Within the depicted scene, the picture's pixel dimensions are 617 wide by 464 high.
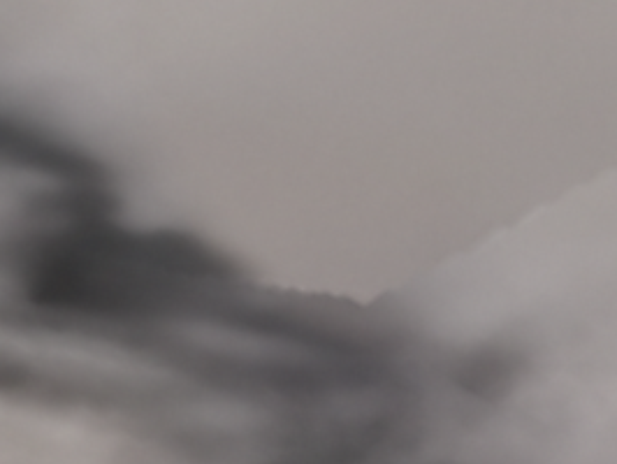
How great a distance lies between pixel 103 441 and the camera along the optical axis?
0.688 metres

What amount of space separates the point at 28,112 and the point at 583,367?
9.6 cm

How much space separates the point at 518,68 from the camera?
0.732m

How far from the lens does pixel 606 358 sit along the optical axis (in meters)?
0.690

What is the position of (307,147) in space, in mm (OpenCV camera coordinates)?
(0, -12, 725)

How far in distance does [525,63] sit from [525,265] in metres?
0.041

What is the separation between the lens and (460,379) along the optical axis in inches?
27.18

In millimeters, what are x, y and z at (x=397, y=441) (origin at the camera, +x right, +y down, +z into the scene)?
(12, 28, 683)

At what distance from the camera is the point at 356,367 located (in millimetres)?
694

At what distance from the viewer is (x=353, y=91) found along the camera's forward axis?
2.402 ft

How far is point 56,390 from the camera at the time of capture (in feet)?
2.282

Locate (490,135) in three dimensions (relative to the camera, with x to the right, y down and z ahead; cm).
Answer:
(2.6, -1.4, 72.3)

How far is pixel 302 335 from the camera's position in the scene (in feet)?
2.293

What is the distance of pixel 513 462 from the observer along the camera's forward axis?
679 mm
